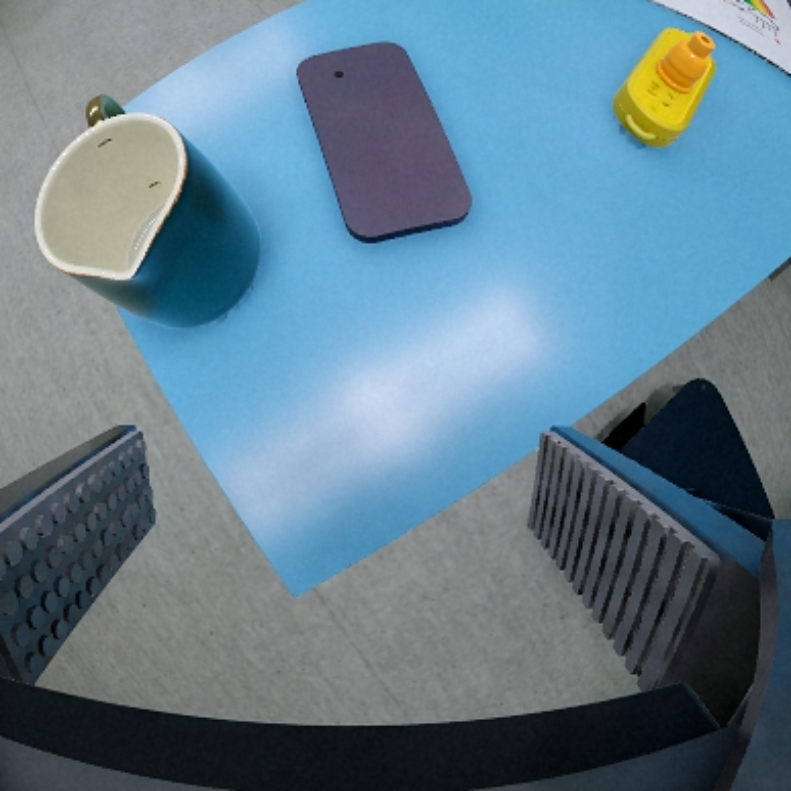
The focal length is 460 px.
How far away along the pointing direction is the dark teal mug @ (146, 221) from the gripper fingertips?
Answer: Approximately 20.9 cm
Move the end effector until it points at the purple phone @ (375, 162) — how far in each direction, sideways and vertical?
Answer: 1.8 cm to the right, then 13.1 cm up
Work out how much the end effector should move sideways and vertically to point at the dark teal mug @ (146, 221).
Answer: 13.9 cm to the left, then 10.2 cm up
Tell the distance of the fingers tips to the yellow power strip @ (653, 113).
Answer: Approximately 35.1 cm
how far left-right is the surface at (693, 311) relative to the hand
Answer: 25.0 cm to the right
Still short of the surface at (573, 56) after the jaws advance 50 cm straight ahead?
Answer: No
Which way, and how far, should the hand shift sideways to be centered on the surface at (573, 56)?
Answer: 18.3 cm to the right
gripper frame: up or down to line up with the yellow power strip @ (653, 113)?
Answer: Up
